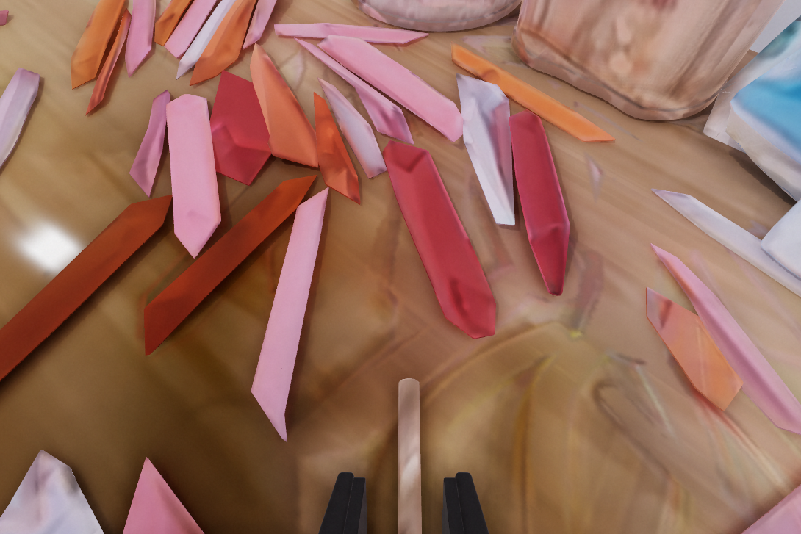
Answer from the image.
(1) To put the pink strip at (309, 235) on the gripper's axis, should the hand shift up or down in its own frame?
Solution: In the gripper's own frame, the vertical direction toward the pink strip at (309, 235) is up.
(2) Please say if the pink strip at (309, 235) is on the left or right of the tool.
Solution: For the pink strip at (309, 235), it's left.
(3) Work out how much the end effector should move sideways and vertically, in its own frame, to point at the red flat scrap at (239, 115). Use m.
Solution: Move the gripper 0.080 meters left and 0.113 meters up.
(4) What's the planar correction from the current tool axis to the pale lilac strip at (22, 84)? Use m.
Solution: To center the pale lilac strip at (22, 84) on the tool axis, the gripper moves 0.195 meters left and 0.130 meters up.
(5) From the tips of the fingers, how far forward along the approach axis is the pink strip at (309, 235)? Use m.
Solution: About 0.077 meters.
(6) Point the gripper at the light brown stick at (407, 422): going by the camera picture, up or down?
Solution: In the picture, up.
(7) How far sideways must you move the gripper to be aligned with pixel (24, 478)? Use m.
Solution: Roughly 0.115 meters left for pixel (24, 478).
